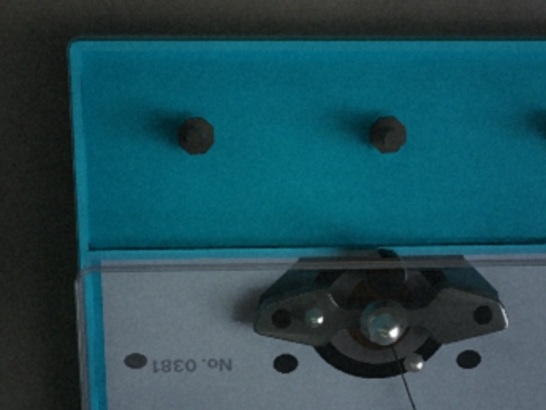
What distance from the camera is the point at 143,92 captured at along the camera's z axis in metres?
0.144

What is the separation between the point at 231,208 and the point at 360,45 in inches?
1.23

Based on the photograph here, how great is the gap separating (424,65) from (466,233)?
27 mm

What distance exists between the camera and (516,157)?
0.151 meters

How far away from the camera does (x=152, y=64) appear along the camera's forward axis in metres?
0.143

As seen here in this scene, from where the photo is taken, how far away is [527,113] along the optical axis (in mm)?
149

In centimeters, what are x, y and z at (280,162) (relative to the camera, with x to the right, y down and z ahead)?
(0.1, -0.7, 14.8)

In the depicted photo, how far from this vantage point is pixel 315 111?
0.146m

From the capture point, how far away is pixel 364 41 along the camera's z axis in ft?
0.470

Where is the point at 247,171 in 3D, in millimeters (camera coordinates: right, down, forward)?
(-4, -5, 148)

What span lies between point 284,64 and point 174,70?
16mm

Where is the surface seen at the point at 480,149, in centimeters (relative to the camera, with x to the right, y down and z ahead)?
(3.2, -0.9, 15.0)

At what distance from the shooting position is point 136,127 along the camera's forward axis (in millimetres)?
145

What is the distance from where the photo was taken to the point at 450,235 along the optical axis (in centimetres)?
15.3

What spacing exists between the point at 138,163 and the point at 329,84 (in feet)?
0.102

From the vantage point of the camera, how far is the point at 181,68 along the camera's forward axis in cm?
14.3

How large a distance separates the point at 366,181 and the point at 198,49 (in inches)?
1.28

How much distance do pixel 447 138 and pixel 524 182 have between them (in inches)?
0.57
